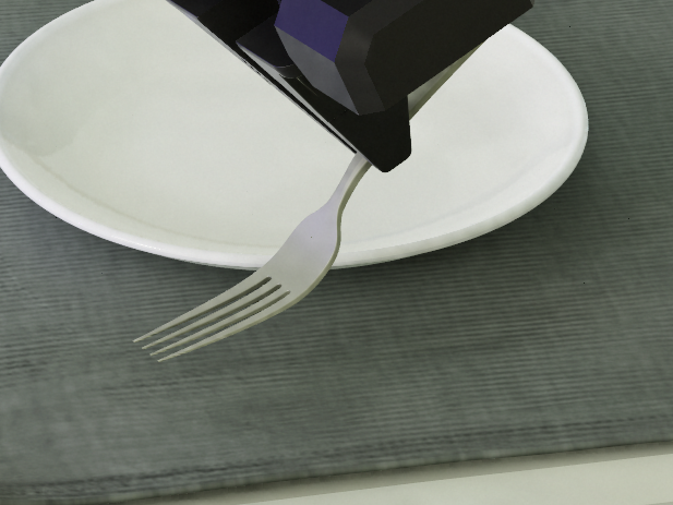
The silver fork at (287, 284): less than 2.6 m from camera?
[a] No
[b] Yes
b

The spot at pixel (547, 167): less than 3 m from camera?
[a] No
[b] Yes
b

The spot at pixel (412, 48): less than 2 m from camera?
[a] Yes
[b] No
a

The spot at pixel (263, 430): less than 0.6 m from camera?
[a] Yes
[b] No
b

